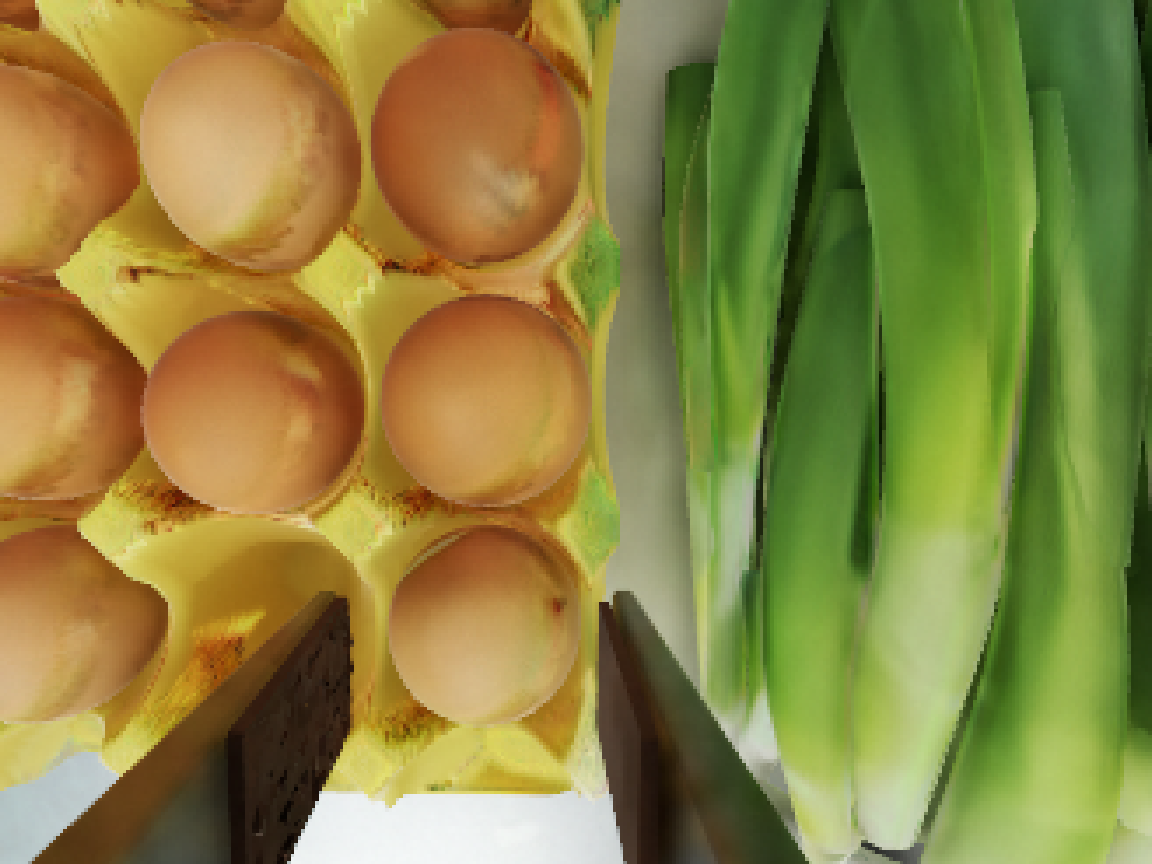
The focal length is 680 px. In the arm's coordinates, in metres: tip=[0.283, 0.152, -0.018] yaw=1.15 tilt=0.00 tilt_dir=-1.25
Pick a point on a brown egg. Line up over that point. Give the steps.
Brown egg: pixel (456, 620)
Going straight down, the gripper lands at: (477, 647)
Offset right in the picture ≈ -0.004 m
Offset up in the picture ≈ 0.005 m
Picture right, in the arm's axes = (cos(yaw), sin(yaw)) = (cos(1.15), sin(1.15)) = (0.408, 0.913)
Picture up, in the arm's axes = (-sin(yaw), cos(yaw)) = (-0.913, 0.408)
Move = offset right · picture right + offset up · picture up = -0.004 · (0.408, 0.913) + 0.005 · (-0.913, 0.408) = (-0.006, -0.002) m
New position = tip + move = (0.283, 0.152) + (-0.006, -0.002) = (0.277, 0.150) m
Distance to move = √((-0.006)² + (-0.002)²) = 0.006 m
Lined up before the move (within 0.02 m)? 0.006 < 0.02, so yes
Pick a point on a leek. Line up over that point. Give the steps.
Leek: pixel (943, 295)
Going straight down, the gripper lands at: (477, 647)
Offset right in the picture ≈ 0.093 m
Offset up in the picture ≈ 0.068 m
Picture right, in the arm's axes = (cos(yaw), sin(yaw)) = (cos(1.15), sin(1.15)) = (0.408, 0.913)
Picture up, in the arm's axes = (-sin(yaw), cos(yaw)) = (-0.913, 0.408)
Move = offset right · picture right + offset up · picture up = 0.093 · (0.408, 0.913) + 0.068 · (-0.913, 0.408) = (-0.024, 0.113) m
New position = tip + move = (0.283, 0.152) + (-0.024, 0.113) = (0.259, 0.265) m
Distance to move = √((-0.024)² + 0.113²) = 0.116 m
Lined up before the move (within 0.02 m)? 0.116 ≥ 0.02, so no
